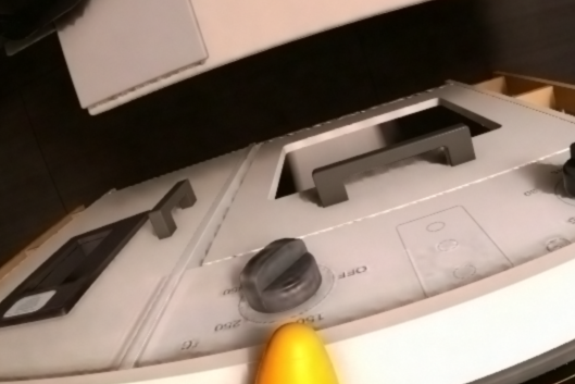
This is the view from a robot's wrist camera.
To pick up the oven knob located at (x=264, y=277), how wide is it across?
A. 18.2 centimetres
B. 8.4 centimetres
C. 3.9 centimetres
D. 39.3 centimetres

C

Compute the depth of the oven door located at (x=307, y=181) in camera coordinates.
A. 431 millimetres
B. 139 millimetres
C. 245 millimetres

A

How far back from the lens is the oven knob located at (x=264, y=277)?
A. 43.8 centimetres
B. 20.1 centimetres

B

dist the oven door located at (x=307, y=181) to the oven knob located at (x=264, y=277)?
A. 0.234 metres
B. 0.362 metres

A

